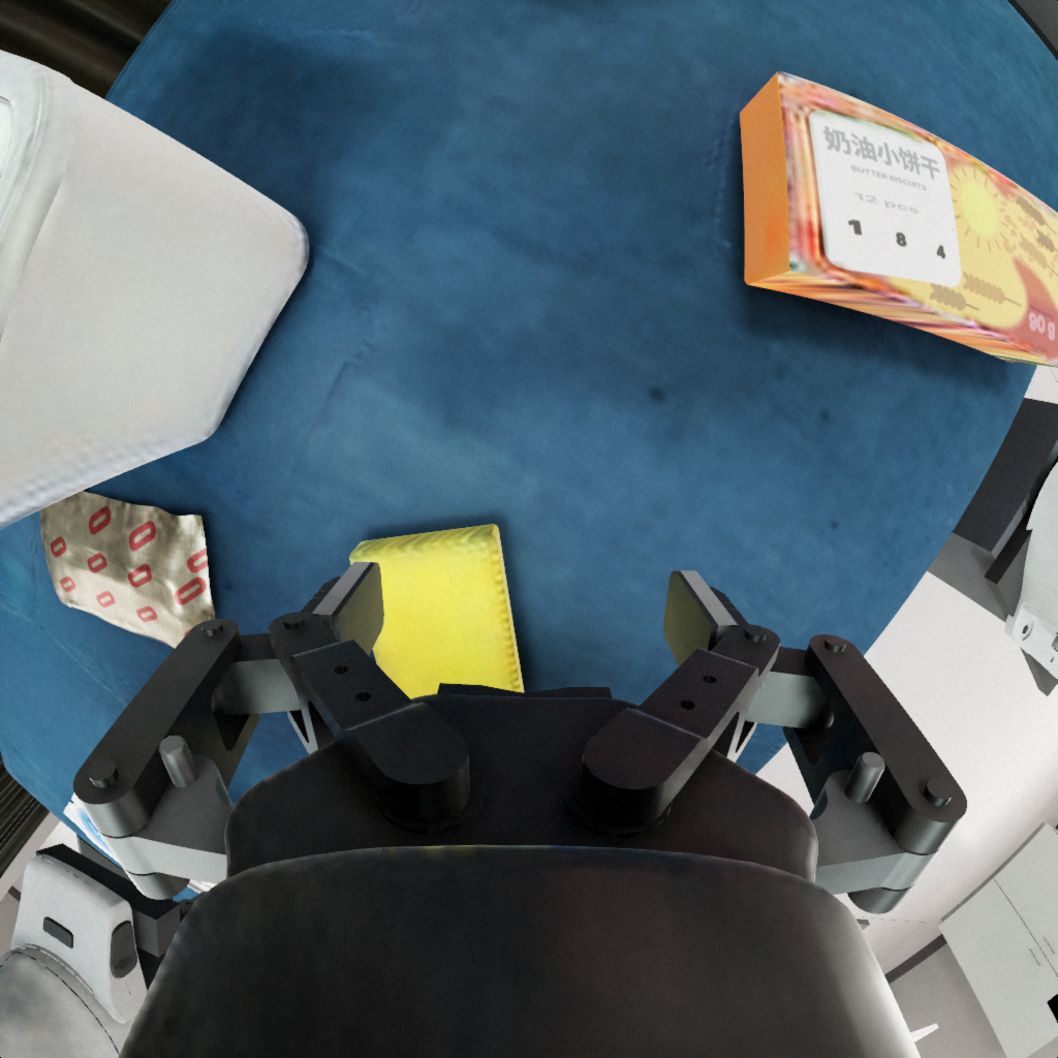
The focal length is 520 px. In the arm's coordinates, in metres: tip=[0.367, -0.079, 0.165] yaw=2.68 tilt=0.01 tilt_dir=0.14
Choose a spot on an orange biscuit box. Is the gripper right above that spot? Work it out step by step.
Orange biscuit box: pixel (967, 248)
Going straight down, the gripper lands at: (526, 507)
Gap right in the picture ≈ 0.202 m
Gap up in the picture ≈ 0.149 m
Picture right, in the arm's axes = (cos(yaw), sin(yaw)) = (cos(2.68), sin(2.68)) = (-0.895, 0.445)
Picture up, in the arm's axes = (-sin(yaw), cos(yaw)) = (-0.445, -0.895)
Move = gap right × picture right + gap up × picture up = 0.202 × (-0.895, 0.445) + 0.149 × (-0.445, -0.895) = (-0.247, -0.043) m
Goal = tip + move = (0.367, -0.079) + (-0.247, -0.043) = (0.120, -0.122) m
Length of the move = √((-0.247)² + (-0.043)²) = 0.251 m
Lined up (within 0.02 m)? 0.251 ≥ 0.02, so no
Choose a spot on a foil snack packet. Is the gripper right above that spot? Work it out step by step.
Foil snack packet: pixel (144, 584)
Going straight down, the gripper lands at: (526, 507)
Gap right in the picture ≈ -0.219 m
Gap up in the picture ≈ -0.044 m
Picture right, in the arm's axes = (cos(yaw), sin(yaw)) = (cos(2.68), sin(2.68)) = (-0.895, 0.445)
Picture up, in the arm's axes = (-sin(yaw), cos(yaw)) = (-0.445, -0.895)
Move = gap right × picture right + gap up × picture up = -0.219 × (-0.895, 0.445) + (-0.044) × (-0.445, -0.895) = (0.216, -0.058) m
Goal = tip + move = (0.367, -0.079) + (0.216, -0.058) = (0.583, -0.137) m
Length of the move = √(0.216² + (-0.058)²) = 0.224 m
Lined up (within 0.02 m)? 0.224 ≥ 0.02, so no
